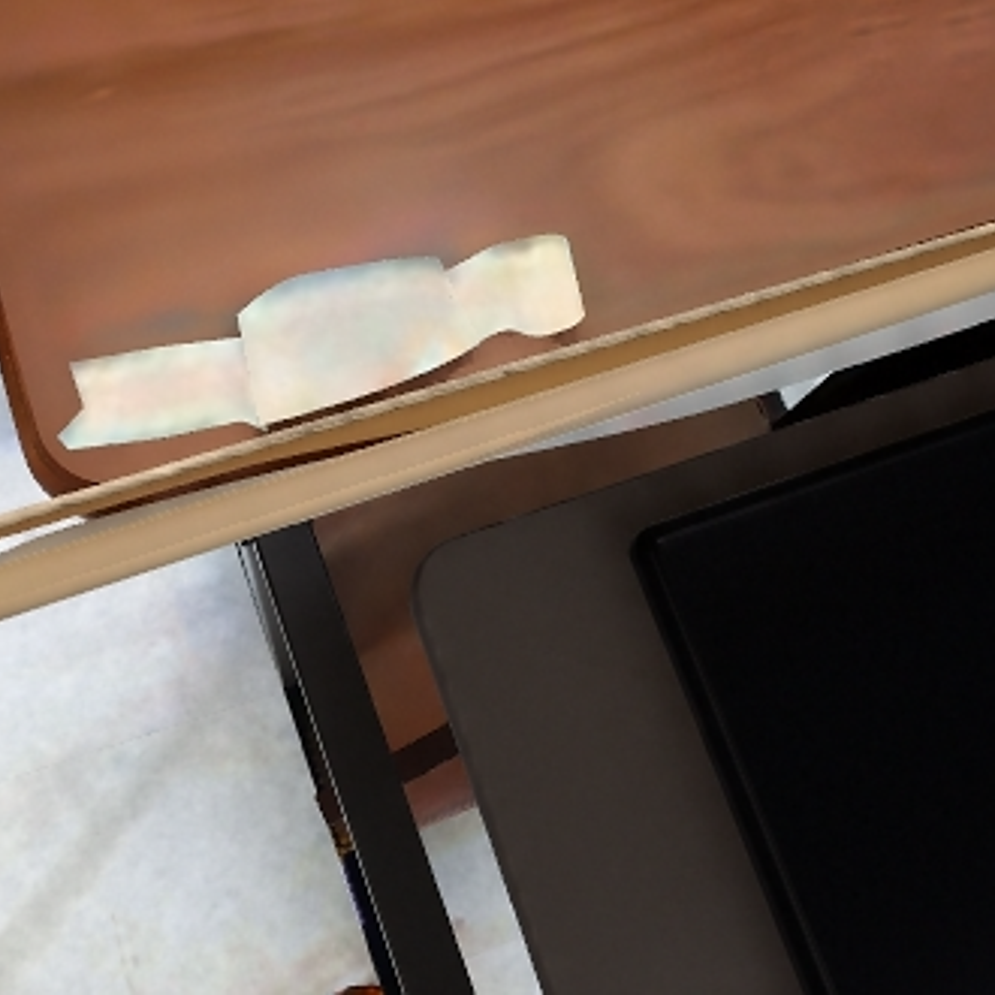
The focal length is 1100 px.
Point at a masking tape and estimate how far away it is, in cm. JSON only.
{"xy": [125, 396], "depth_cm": 22.8}
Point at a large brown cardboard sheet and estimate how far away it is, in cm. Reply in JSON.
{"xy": [918, 312], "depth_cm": 8.9}
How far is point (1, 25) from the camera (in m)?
0.254
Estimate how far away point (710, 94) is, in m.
0.286
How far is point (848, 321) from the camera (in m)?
0.087
